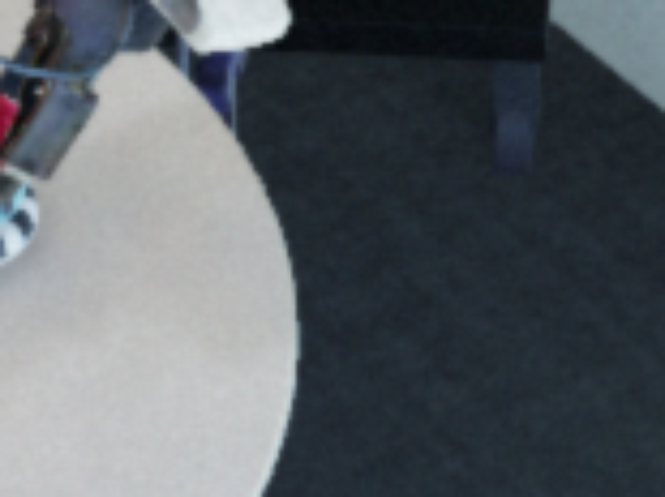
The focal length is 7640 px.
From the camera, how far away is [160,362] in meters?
4.175

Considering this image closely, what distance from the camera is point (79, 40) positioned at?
4128 mm

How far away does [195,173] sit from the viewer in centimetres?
430.6

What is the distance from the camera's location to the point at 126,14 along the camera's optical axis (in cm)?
408.7

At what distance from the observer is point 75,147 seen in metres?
4.325

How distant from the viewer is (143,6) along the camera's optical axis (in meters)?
4.111

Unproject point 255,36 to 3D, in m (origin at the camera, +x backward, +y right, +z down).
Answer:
(-4.088, -0.041, -0.113)

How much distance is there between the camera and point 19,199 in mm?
4225

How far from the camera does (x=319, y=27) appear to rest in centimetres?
594.3

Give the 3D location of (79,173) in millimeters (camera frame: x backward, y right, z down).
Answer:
(-4307, -143, -42)

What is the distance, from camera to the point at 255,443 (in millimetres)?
4120
